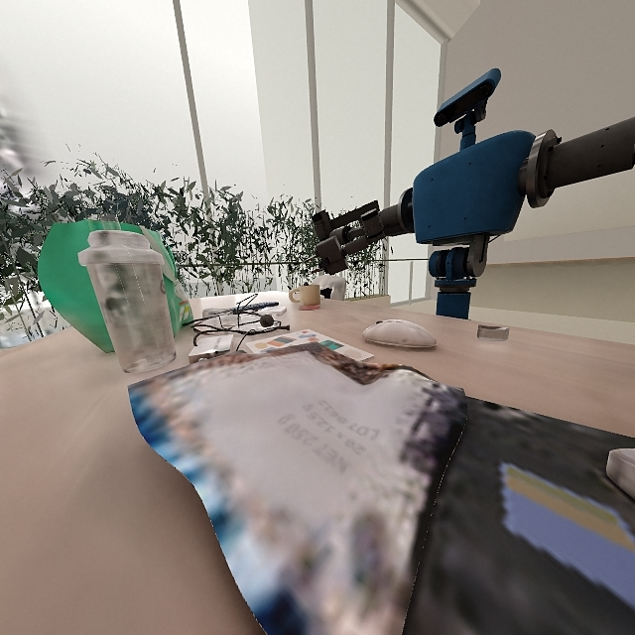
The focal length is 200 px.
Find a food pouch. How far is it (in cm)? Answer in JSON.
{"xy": [338, 522], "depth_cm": 9.4}
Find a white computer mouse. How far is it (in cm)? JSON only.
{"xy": [390, 329], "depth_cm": 35.9}
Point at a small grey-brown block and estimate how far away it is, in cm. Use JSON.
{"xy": [498, 333], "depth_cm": 35.8}
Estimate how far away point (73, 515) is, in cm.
12.4
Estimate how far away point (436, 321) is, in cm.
51.1
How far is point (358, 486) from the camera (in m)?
0.110
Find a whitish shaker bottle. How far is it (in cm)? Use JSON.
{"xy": [146, 348], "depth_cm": 30.8}
